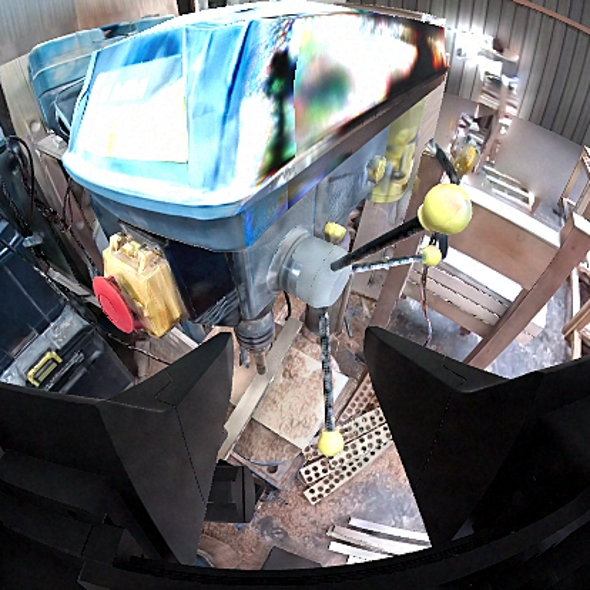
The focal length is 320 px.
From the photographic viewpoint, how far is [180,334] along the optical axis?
0.901 meters

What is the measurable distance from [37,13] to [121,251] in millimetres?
1010

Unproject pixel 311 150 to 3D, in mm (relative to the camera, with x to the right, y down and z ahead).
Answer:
(8, -66, 136)

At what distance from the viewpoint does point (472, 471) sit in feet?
0.167

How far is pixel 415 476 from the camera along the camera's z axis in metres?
0.072

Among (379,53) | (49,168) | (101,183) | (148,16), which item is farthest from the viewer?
(49,168)

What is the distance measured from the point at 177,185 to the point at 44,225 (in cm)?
110.5

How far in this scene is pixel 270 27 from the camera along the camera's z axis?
9.4 centimetres

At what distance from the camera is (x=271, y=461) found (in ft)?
1.550

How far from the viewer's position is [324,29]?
0.386 ft

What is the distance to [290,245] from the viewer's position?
27.8cm

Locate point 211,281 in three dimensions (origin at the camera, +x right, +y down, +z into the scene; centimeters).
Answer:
(-5.9, -0.9, 22.1)

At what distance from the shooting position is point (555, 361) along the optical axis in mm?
1035

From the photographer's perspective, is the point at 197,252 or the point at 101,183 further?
the point at 197,252

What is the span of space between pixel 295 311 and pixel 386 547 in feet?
2.822

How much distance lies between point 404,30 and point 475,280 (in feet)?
1.871

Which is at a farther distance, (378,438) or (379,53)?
(378,438)
